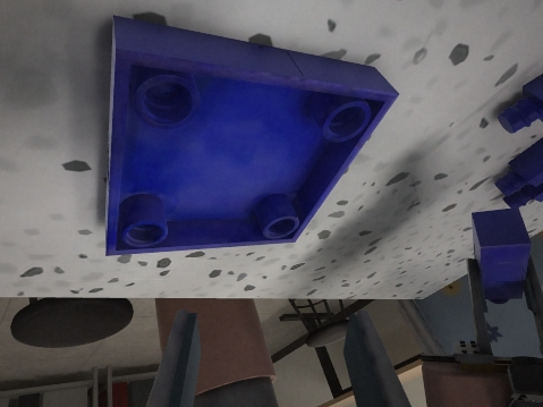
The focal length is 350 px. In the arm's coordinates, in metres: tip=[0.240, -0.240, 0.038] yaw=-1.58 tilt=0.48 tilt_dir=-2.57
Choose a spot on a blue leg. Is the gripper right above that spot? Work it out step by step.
Blue leg: at (500, 246)
Spot straight below the gripper: (201, 106)
Offset right in the image ≈ 0.185 m
Offset up in the image ≈ -0.085 m
Image right, in the arm's axes = (cos(yaw), sin(yaw)) = (cos(-1.58), sin(-1.58)) = (-0.009, -1.000)
Image up, in the arm's axes = (-sin(yaw), cos(yaw)) = (1.000, -0.009)
Move = offset right × image right + offset up × image up = 0.185 × (-0.009, -1.000) + (-0.085) × (1.000, -0.009) = (-0.087, -0.184) m
New position = tip + move = (0.240, -0.240) + (-0.087, -0.184) = (0.153, -0.424) m
Distance to move = √((-0.087)² + (-0.184)²) = 0.204 m
Lined up (within 0.02 m)? 0.204 ≥ 0.02, so no
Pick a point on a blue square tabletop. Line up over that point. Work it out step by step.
Blue square tabletop: at (235, 141)
Spot straight below the gripper: (201, 106)
Offset right in the image ≈ 0.019 m
Offset up in the image ≈ -0.034 m
Image right, in the arm's axes = (cos(yaw), sin(yaw)) = (cos(-1.58), sin(-1.58)) = (-0.009, -1.000)
Image up, in the arm's axes = (-sin(yaw), cos(yaw)) = (1.000, -0.009)
Move = offset right × image right + offset up × image up = 0.019 × (-0.009, -1.000) + (-0.034) × (1.000, -0.009) = (-0.034, -0.019) m
New position = tip + move = (0.240, -0.240) + (-0.034, -0.019) = (0.206, -0.259) m
Distance to move = √((-0.034)² + (-0.019)²) = 0.039 m
Already lined up (within 0.02 m)? 0.039 ≥ 0.02, so no
